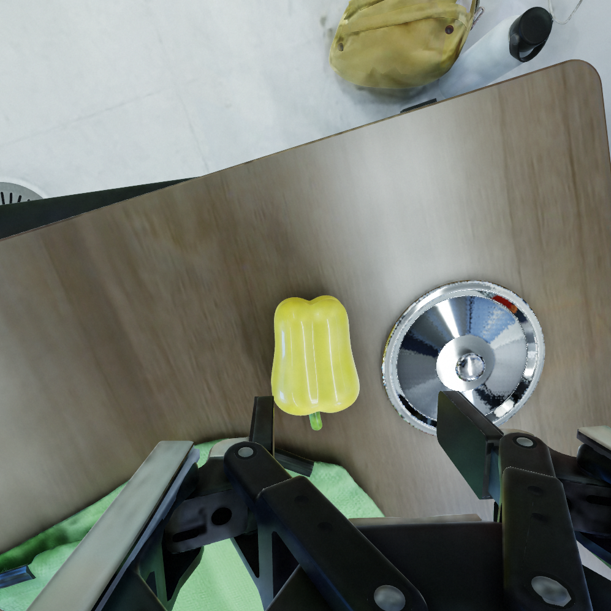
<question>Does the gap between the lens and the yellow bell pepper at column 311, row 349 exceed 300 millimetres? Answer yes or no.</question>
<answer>No.</answer>
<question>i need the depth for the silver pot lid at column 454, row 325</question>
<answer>About 244 millimetres from the camera.</answer>
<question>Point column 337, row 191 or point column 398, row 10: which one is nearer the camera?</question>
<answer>That would be point column 337, row 191.</answer>
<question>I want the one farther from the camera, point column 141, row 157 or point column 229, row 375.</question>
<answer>Farther: point column 141, row 157</answer>
